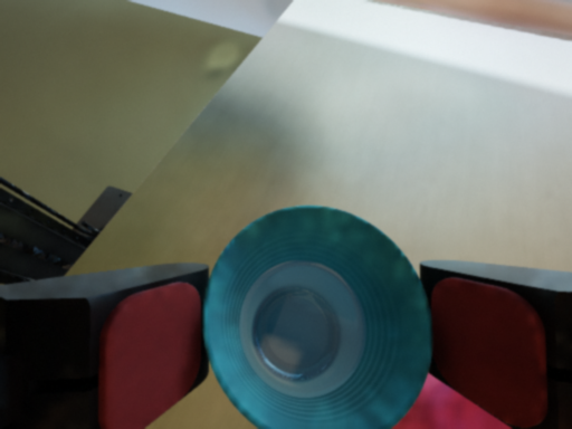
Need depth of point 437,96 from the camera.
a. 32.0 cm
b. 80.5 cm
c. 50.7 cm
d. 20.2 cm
c
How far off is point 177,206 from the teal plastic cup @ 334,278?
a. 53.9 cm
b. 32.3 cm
b
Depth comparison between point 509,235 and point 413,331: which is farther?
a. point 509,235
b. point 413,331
a
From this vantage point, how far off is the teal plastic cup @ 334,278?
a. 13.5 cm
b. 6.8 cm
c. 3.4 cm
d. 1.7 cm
a
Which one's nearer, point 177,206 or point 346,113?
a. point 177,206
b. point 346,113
a
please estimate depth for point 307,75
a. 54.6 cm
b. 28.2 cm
a
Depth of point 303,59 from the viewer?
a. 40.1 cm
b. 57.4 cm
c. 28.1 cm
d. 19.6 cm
b
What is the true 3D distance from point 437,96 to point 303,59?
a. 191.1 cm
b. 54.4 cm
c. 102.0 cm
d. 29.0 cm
d
